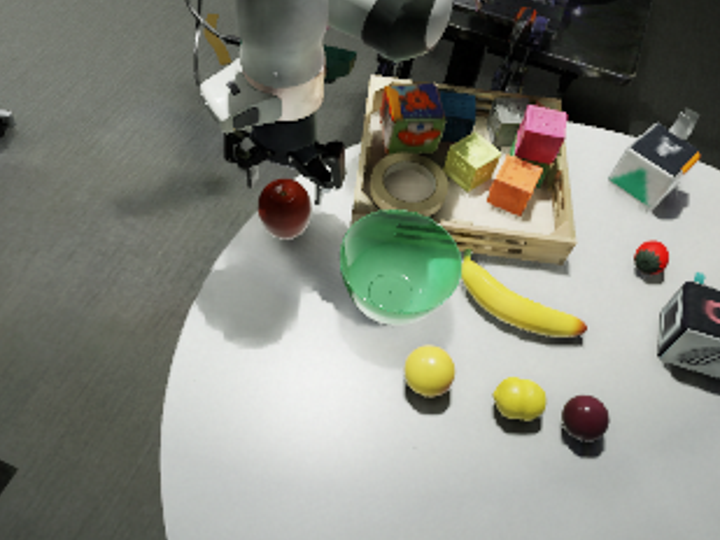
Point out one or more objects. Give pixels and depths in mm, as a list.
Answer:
- green bowl [418, 252]: 846 mm
- yellow lemon [530, 399]: 732 mm
- yellow fruit [429, 380]: 727 mm

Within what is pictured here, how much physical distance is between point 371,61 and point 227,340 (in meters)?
1.682

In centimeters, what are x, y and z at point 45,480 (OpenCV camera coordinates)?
(-69.1, 46.0, 134.4)

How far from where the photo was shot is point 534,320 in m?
0.804

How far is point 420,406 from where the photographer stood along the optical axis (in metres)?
0.761

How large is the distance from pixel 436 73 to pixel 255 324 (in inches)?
65.69

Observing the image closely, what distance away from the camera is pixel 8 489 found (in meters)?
1.324

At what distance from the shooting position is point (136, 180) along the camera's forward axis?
1.831 metres

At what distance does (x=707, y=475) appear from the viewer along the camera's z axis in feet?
2.469

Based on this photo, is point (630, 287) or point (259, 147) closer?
point (259, 147)

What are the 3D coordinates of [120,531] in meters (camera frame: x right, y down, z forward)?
(-0.509, 0.550, 1.307)

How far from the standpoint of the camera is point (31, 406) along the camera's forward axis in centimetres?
142.9

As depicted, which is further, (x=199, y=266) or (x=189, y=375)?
(x=199, y=266)

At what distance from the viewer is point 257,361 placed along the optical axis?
769 mm

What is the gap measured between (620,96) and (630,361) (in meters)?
1.688

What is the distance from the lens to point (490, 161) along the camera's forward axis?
0.915 m

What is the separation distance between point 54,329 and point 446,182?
1118 millimetres

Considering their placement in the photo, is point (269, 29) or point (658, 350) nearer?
point (269, 29)
